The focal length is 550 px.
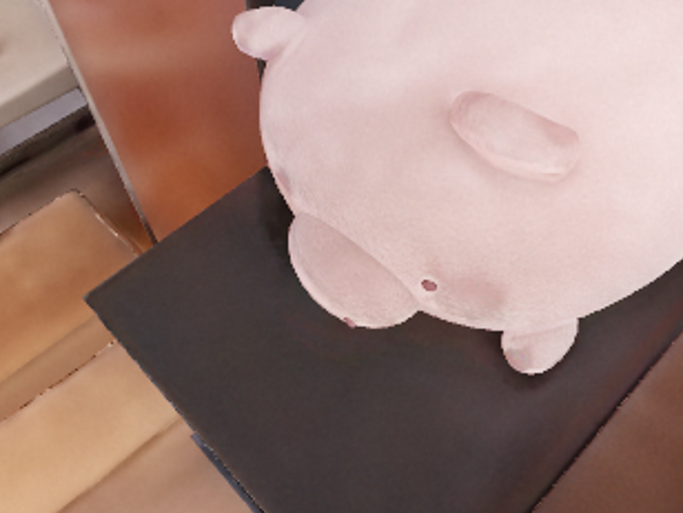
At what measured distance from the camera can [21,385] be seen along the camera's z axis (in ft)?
4.137

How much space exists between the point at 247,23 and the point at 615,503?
0.929 ft

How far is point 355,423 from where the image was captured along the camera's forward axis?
0.309 m

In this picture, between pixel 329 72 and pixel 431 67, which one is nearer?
pixel 431 67

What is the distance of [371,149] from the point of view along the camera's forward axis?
237 millimetres

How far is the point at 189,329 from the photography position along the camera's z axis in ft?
1.247

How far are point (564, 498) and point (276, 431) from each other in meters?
0.163

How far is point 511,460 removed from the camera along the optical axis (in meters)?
0.273

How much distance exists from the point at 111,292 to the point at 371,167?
0.840 ft

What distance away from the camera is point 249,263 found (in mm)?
406

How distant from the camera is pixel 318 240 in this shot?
26.7 cm

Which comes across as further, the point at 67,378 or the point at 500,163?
the point at 67,378

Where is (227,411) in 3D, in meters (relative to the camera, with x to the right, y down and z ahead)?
(-0.065, 0.093, 0.334)

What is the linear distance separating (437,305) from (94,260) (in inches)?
46.40

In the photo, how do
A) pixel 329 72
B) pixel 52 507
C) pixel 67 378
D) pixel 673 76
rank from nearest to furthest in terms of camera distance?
pixel 673 76
pixel 329 72
pixel 67 378
pixel 52 507

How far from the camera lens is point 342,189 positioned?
24.9 cm

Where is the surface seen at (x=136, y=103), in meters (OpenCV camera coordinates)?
(-0.271, -0.203, 0.844)

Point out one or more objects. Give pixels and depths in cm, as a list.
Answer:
- pink pig [471,72]: 22.5 cm
